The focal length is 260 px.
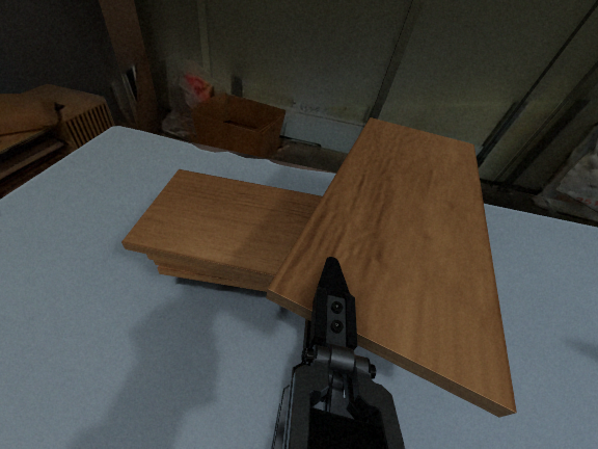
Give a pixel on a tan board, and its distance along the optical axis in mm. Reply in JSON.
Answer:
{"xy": [389, 214], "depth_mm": 218}

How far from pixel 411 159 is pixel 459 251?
12.6 cm

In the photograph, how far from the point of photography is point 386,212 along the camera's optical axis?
0.22m

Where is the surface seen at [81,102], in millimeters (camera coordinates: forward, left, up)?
(1422, 1327, 744)

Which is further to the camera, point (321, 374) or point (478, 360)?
point (478, 360)

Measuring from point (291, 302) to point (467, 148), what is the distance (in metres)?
0.30

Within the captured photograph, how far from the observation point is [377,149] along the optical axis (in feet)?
0.98

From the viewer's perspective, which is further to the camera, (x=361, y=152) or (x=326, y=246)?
(x=361, y=152)

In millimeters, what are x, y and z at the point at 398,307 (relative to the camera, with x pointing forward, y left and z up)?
(158, -55, -47)

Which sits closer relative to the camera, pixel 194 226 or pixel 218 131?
pixel 194 226

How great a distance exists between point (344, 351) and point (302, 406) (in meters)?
0.03

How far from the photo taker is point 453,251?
0.655 ft

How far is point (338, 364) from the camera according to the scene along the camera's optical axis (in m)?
0.11

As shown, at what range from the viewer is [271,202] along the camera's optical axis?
0.987 ft

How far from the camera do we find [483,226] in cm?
22.6

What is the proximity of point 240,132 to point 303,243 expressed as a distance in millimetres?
1764

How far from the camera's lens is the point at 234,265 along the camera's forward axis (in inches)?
9.18

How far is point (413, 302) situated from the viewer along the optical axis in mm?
162
